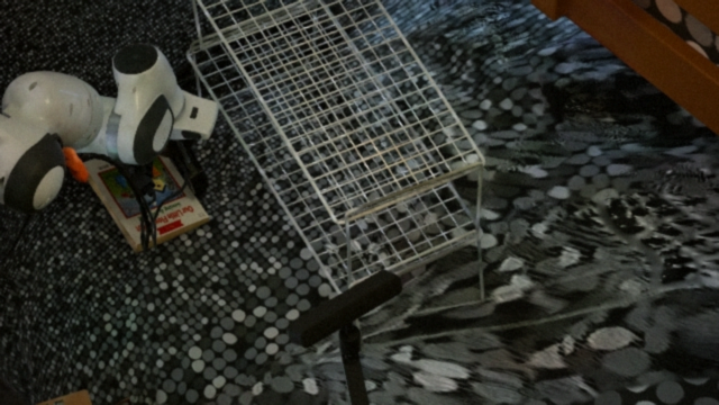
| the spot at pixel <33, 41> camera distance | 4.27 m |
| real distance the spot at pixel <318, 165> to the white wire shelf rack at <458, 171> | 0.50 m |
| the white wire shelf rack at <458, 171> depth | 3.85 m |
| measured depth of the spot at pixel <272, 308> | 4.13 m |
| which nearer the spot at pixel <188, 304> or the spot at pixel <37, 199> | the spot at pixel <37, 199> |
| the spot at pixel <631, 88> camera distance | 4.40 m |
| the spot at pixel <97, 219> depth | 4.26 m |
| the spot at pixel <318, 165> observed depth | 4.30 m |
